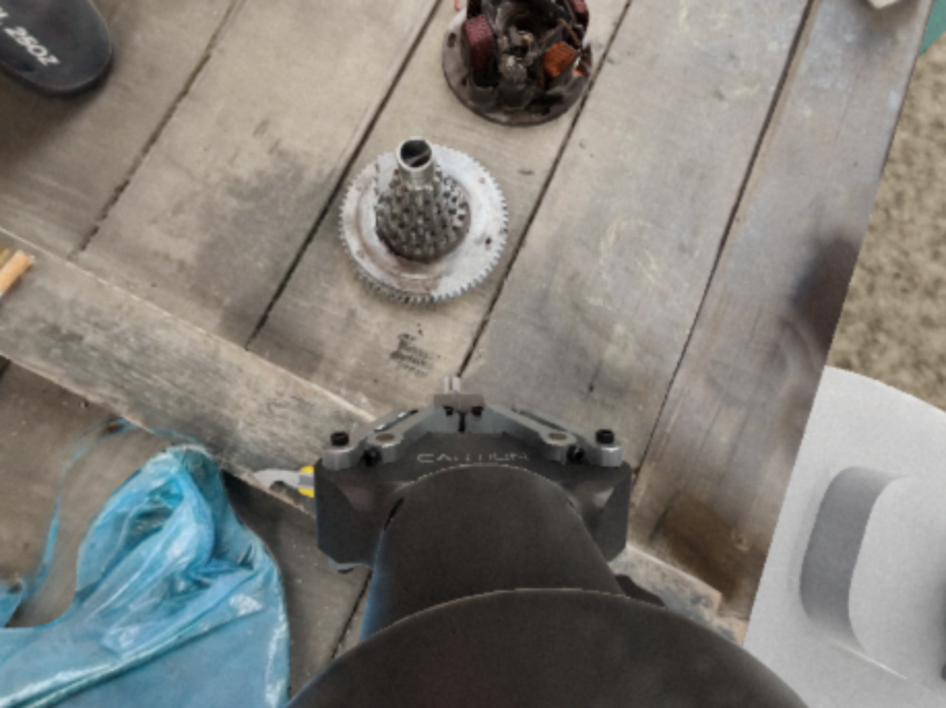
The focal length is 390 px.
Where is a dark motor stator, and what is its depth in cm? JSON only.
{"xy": [513, 42], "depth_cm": 27.4}
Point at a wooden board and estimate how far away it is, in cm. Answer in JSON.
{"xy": [122, 343], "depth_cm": 25.8}
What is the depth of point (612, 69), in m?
0.32
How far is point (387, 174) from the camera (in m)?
0.28
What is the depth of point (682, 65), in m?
0.32
